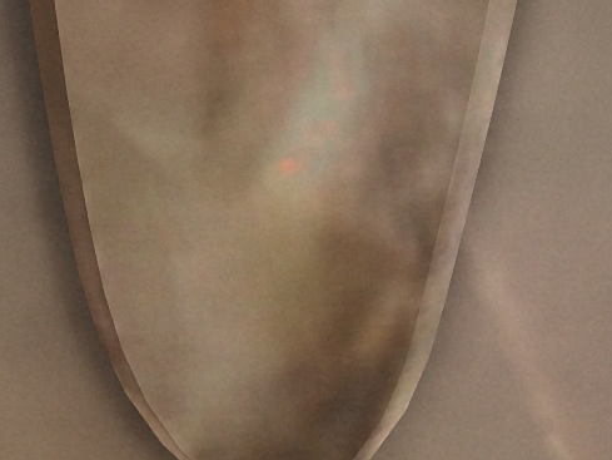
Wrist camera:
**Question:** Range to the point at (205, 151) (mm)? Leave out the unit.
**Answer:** 112

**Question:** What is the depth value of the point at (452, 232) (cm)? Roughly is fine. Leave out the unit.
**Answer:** 12

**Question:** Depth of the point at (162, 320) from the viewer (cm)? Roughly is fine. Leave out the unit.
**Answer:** 12

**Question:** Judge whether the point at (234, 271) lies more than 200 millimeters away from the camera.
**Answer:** no

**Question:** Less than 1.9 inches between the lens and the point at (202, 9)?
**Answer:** no

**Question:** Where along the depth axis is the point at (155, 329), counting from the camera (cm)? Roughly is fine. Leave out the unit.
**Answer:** 12

